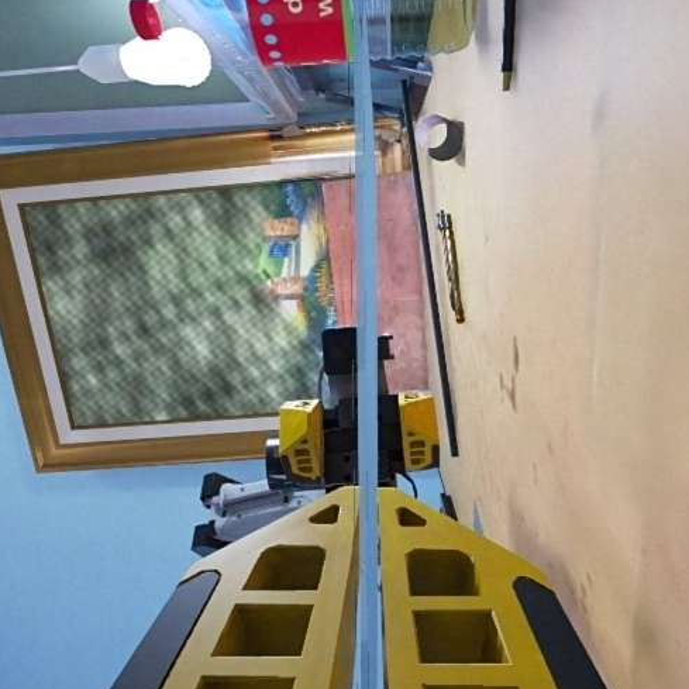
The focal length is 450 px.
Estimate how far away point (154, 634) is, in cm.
5.8
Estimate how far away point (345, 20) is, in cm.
35.2
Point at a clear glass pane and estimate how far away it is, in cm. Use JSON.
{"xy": [358, 65], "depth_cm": 6.2}
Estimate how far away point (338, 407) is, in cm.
37.0
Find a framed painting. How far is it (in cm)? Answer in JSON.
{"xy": [141, 255], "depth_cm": 118.7}
